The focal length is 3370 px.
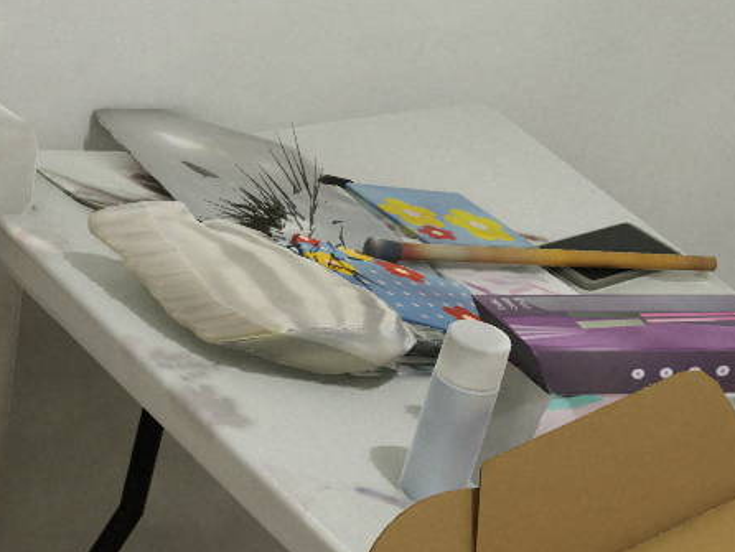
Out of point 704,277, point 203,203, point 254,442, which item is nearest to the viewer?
point 254,442

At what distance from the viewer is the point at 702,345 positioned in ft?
9.125

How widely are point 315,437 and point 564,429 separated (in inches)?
12.15

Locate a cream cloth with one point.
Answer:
(294, 307)

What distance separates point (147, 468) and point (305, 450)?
52.2 cm

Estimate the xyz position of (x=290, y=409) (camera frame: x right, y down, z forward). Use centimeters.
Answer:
(-6.3, 11.1, 279.8)

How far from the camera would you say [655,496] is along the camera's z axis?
257.4 cm

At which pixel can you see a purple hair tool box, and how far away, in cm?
(650, 345), 275.7 cm

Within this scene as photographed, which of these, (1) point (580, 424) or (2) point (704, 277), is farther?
(2) point (704, 277)

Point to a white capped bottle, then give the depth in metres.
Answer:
(442, 437), 2.680 metres

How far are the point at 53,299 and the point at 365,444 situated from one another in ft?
1.067

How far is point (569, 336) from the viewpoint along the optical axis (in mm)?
2736

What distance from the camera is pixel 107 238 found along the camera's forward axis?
9.493 ft

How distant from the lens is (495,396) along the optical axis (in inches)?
105.48

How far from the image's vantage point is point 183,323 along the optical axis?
2841 mm

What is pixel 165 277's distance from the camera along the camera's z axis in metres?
2.855

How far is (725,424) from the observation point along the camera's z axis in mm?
2585

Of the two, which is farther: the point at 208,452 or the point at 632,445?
the point at 208,452

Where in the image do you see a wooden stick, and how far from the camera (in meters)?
(500, 256), 3.144 meters

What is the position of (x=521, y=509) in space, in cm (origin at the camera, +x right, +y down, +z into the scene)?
(11.5, 17.5, 252.5)

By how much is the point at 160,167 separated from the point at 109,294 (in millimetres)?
261
